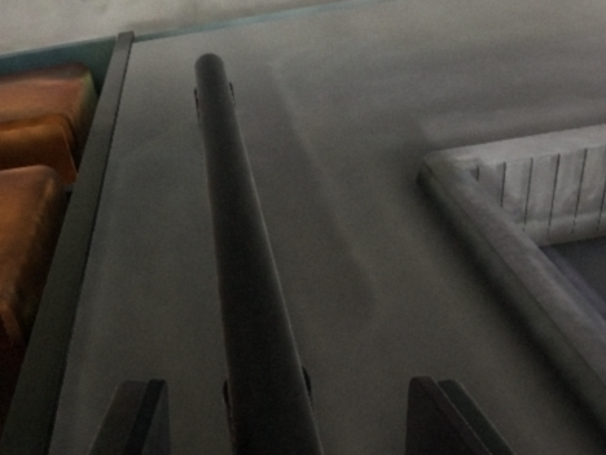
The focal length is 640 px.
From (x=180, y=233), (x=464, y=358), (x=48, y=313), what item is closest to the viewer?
(x=464, y=358)

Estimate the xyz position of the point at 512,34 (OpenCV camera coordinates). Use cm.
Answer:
(10.5, -9.7, 34.2)

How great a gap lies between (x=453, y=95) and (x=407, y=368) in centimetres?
16.6

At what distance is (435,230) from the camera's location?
188 mm

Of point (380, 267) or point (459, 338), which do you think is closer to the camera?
point (459, 338)

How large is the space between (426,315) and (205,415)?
2.29 inches

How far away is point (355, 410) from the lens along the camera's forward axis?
0.131 m

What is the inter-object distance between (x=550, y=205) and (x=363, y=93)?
0.107m

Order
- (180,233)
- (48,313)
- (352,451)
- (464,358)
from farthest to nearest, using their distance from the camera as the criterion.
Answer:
(180,233), (48,313), (464,358), (352,451)

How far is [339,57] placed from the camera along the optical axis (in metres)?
0.339

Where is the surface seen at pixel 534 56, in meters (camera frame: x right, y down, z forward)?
(0.105, -0.078, 0.309)

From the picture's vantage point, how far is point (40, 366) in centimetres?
15.5

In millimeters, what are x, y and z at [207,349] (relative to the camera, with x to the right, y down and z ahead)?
(-23, 29, 151)

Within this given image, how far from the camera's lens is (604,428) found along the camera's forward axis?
12.2cm

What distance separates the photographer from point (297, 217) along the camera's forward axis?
20.1cm

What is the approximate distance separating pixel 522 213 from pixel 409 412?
0.424 ft

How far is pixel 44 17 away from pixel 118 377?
37.5cm

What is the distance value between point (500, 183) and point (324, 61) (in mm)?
157

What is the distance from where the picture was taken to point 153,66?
0.361 meters

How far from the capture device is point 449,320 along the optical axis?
0.154 metres

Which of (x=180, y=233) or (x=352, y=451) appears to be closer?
(x=352, y=451)

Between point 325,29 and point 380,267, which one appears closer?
point 380,267

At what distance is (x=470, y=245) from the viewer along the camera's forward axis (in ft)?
0.576
